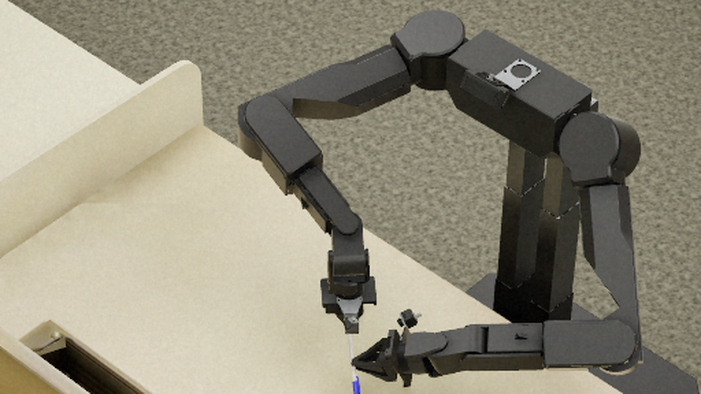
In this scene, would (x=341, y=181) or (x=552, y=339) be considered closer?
(x=552, y=339)

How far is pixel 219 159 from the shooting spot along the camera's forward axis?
4.908 meters

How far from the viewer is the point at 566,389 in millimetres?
4448

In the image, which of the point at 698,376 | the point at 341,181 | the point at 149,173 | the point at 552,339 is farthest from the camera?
the point at 341,181

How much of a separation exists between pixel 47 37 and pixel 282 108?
3.364 feet

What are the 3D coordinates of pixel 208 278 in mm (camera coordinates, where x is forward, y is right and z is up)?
(4655, -282, -162)

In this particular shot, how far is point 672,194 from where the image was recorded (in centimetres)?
591.5

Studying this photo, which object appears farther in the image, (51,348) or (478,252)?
(478,252)

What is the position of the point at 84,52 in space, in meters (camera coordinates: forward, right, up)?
(5.156, -0.587, 0.318)

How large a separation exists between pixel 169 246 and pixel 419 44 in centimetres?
70.1

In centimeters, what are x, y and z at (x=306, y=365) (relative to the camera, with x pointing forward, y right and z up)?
(448.7, -8.5, -32.4)

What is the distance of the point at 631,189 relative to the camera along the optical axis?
19.451 ft

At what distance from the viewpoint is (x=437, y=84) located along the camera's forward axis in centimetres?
445.8

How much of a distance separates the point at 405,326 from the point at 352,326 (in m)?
0.122

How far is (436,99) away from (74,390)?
2280mm

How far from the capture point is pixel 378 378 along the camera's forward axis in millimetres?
4465

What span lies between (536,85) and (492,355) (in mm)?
507

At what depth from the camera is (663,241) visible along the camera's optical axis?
228.10 inches

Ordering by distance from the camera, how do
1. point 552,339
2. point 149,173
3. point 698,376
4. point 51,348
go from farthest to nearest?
point 698,376
point 149,173
point 51,348
point 552,339

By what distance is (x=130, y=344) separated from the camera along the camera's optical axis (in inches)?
178.14

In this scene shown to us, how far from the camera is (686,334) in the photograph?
18.261 feet

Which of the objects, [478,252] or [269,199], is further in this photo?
[478,252]

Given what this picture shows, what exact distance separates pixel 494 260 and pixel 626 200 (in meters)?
1.519
